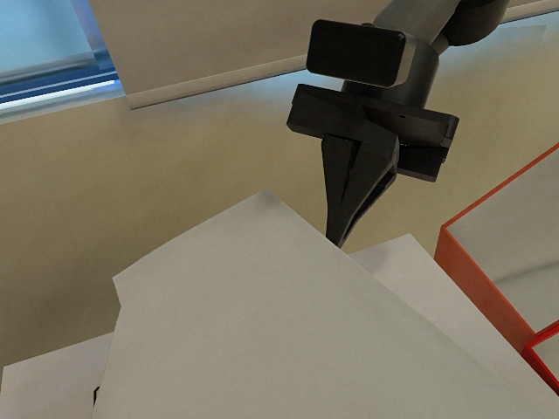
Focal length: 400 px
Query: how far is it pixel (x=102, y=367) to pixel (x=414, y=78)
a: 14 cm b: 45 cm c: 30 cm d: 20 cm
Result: c
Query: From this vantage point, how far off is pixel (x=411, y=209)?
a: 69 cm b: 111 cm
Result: b
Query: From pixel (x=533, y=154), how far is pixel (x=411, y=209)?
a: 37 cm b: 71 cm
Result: a
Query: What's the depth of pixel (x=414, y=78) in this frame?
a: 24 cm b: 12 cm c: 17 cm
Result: a
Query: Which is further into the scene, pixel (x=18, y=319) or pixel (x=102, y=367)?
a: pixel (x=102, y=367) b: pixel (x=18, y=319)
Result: b
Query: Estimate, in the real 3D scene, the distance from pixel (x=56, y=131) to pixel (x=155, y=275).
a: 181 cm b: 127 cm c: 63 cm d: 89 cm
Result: c
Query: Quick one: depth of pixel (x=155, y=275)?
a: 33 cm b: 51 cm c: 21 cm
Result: c
